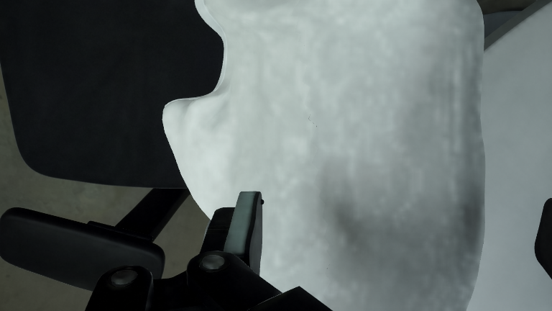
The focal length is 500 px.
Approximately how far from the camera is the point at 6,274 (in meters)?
1.394

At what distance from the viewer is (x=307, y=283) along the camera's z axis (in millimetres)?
193

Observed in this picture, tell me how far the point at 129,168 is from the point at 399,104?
695 millimetres

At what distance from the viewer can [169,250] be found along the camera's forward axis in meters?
1.344

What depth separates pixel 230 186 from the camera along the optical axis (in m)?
0.237

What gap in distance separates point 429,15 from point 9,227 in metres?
0.693

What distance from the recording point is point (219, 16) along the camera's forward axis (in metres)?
0.230

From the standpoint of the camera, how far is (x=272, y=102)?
19.6cm

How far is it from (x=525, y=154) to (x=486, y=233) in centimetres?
8.5

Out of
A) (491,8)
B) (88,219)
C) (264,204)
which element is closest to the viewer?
(264,204)

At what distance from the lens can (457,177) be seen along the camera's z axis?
14.9 centimetres

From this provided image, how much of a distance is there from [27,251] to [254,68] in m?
0.606

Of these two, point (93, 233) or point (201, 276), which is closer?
point (201, 276)

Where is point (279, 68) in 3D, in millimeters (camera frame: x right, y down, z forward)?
(1, -32, 185)

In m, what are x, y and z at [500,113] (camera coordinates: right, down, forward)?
(0.198, -0.037, 0.440)

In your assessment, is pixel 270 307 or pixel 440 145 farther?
pixel 440 145

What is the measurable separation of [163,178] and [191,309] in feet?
2.321

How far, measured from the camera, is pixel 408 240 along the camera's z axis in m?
0.159

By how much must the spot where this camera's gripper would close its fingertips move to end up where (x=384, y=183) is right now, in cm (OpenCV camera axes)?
(-0.4, -0.7, -0.8)

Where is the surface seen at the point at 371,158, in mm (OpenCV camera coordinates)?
(30, 1, 159)

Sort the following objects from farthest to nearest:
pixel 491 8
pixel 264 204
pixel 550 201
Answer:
pixel 491 8 → pixel 264 204 → pixel 550 201

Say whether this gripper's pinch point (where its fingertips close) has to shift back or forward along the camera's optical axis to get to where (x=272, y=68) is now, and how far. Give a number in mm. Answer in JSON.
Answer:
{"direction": "forward", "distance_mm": 23}

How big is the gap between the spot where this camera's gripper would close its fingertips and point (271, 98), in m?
0.063

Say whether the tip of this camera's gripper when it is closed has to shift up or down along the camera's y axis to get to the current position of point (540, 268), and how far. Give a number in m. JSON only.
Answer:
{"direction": "down", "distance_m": 0.095}

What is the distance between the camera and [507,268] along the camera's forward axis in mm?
496

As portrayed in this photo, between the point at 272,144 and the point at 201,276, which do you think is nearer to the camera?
the point at 201,276
